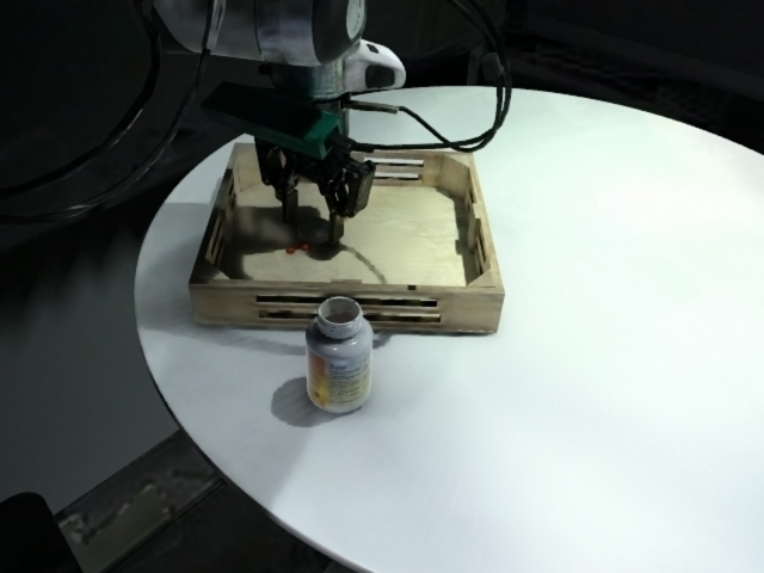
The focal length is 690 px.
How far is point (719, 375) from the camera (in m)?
0.657
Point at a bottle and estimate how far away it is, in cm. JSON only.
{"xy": [338, 326], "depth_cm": 54.4}
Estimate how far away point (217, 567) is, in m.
1.593
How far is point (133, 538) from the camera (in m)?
1.632
